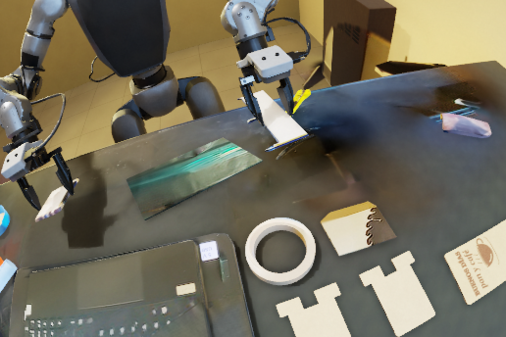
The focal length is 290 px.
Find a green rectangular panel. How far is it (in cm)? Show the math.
Location: (158, 182)
Edges: (135, 200), (240, 147)
Size in pixels = √((240 − 135)² + (200 − 147)²) = 118 px
True size ≈ 21.7 cm
Depth = focal length × true size / size in pixels = 290 × 21.7 / 118 = 53.3 cm
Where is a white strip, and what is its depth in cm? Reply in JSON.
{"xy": [274, 120], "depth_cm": 47.8}
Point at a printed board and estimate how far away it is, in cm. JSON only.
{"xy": [498, 244], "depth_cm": 33.4}
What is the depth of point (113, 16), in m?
0.482
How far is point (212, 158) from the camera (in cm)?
52.9
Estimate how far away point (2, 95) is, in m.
0.348
